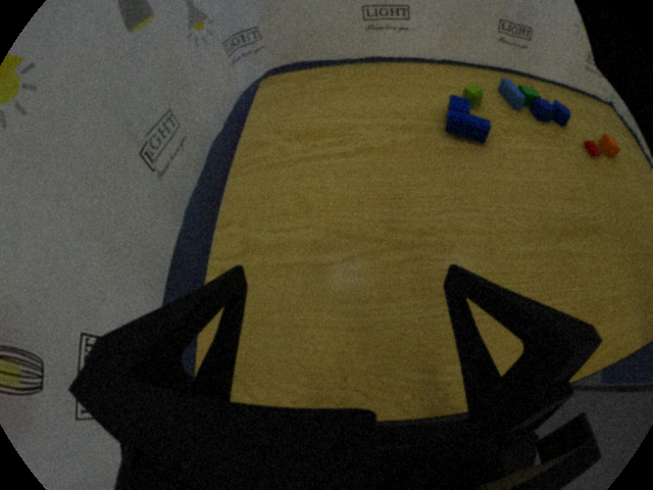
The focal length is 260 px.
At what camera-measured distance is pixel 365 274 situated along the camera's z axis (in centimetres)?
26.5

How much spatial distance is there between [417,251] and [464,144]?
191 millimetres

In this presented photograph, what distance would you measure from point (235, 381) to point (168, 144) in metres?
0.295

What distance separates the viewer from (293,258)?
28.4 centimetres

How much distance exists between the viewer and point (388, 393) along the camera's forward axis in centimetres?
21.3

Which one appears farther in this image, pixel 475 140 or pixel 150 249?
pixel 475 140

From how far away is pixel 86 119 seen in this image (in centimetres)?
14.2

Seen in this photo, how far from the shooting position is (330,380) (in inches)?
8.91

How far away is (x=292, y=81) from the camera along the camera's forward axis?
0.441 meters

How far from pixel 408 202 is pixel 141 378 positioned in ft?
0.972

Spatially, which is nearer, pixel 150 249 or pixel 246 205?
pixel 150 249

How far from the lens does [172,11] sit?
204 mm

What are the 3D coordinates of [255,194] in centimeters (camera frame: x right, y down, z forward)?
(-9.5, -6.8, 33.0)

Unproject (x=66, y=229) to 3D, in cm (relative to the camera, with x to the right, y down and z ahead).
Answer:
(-22.4, -1.4, 14.0)

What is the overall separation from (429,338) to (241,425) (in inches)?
9.17

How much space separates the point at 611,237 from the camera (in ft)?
0.713
